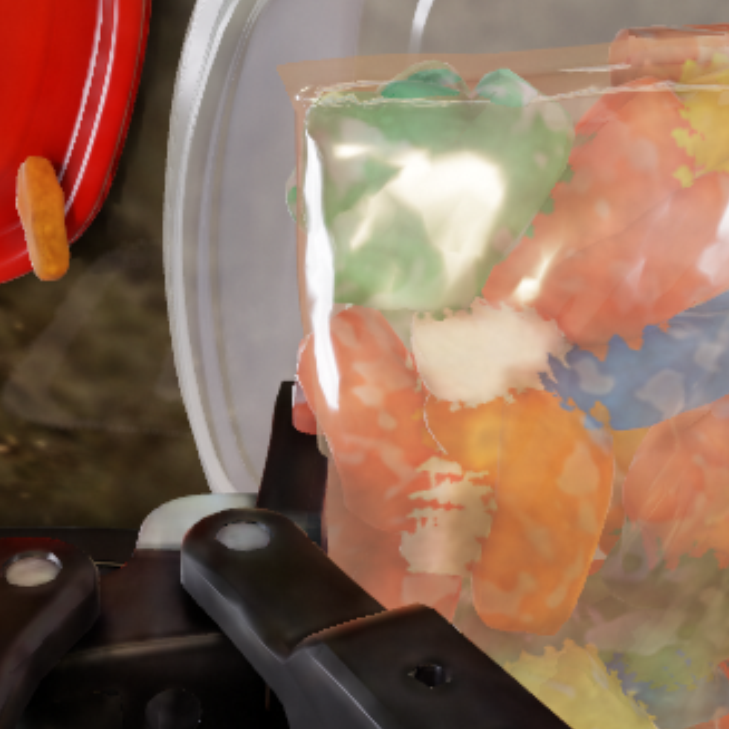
Could you estimate how far the point at column 368, row 661 is from the camera in cm?
Answer: about 9.2 centimeters
Which is farther from the spot the photo was taken from, the point at column 315, row 589 or the small orange stick seen at column 39, row 210?
Answer: the small orange stick seen at column 39, row 210
I need the actual distance from the point at column 368, row 661 to the small orange stick seen at column 39, row 210, not the on-screen one. (Unit: cm)
Answer: about 21.1 centimeters
i need the depth for the point at column 306, row 402
(Unit: cm)
Answer: about 14.2 centimeters
checking depth order, the point at column 159, row 531 or the point at column 90, row 134 nearer the camera?
Answer: the point at column 159, row 531
Estimate how far from the lens the point at column 27, row 489 is. (Unit: cm)
Answer: about 36.0 centimeters
Camera distance of the point at column 65, row 159 in cm?
Answer: about 29.2 centimeters
